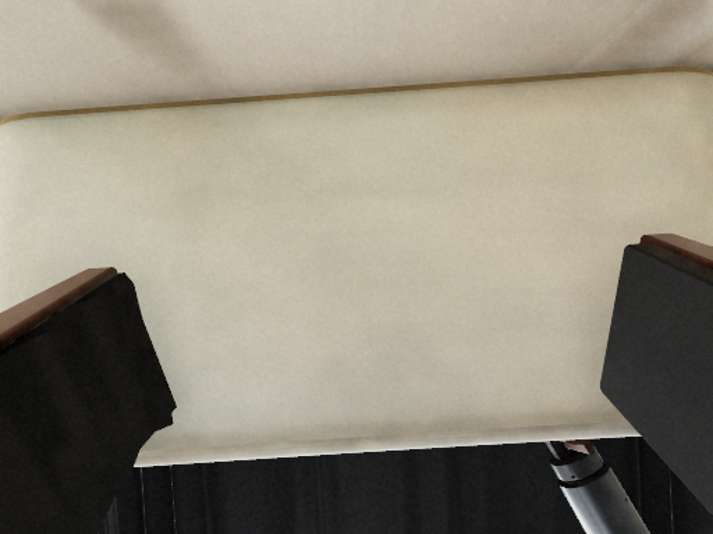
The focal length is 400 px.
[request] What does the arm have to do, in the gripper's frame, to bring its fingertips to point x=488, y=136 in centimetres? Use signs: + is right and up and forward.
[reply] [2.5, 2.8, 3.6]
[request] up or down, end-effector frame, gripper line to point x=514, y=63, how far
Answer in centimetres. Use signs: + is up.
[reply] 4.2
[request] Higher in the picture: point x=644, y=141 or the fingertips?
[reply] point x=644, y=141
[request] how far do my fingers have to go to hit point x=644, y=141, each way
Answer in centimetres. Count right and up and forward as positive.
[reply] [5.8, 2.7, 3.5]
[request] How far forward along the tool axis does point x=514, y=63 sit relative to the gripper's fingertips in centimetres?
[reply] 3.5
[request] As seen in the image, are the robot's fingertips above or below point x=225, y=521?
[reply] above
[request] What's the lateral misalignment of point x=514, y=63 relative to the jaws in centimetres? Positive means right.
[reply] 2.8
